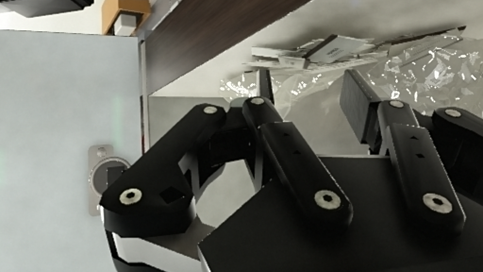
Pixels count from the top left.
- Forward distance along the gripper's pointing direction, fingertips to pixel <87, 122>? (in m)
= 0.070
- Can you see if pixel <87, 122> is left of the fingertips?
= Yes.
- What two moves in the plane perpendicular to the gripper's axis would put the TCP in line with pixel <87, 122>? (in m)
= 0.166 to the left / 0.071 down
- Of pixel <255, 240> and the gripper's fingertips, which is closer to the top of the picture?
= The gripper's fingertips.
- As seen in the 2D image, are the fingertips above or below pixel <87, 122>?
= Above.
